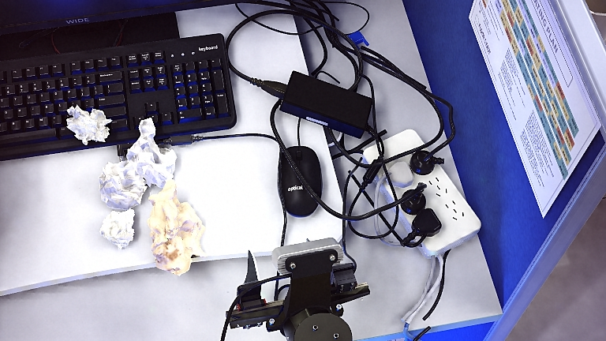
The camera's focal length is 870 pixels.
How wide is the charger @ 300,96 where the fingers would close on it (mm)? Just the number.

66

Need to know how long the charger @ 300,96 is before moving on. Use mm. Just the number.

128

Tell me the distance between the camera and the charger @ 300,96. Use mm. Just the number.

1259

